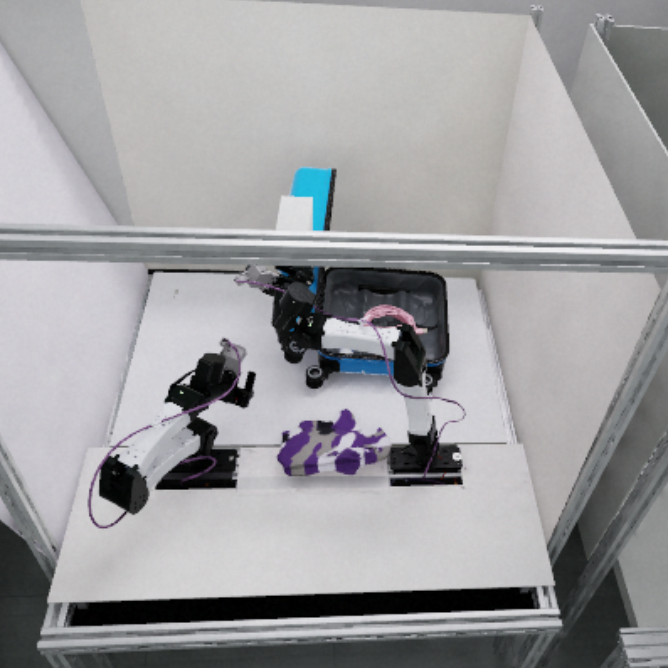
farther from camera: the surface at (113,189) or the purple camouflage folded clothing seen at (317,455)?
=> the surface at (113,189)
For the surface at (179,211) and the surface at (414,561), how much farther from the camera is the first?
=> about 57 cm
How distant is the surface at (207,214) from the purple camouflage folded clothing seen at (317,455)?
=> about 92 cm
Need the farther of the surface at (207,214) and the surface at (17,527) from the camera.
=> the surface at (207,214)
